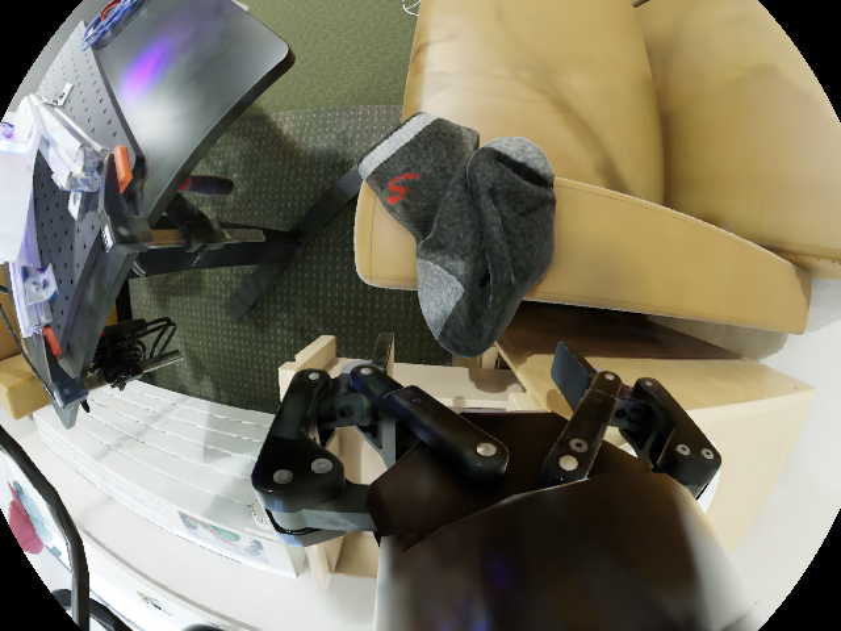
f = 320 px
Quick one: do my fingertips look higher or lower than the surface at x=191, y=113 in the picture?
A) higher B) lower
B
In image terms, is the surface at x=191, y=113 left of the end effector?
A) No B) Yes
B
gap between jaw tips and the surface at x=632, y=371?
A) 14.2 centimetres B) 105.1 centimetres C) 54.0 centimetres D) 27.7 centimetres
D
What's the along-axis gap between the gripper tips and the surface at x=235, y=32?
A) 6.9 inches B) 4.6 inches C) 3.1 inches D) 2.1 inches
C
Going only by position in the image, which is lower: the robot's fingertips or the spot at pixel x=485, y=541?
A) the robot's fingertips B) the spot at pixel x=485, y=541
B
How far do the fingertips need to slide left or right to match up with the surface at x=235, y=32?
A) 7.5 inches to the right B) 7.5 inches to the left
B
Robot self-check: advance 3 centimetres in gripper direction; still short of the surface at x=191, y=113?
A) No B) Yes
B
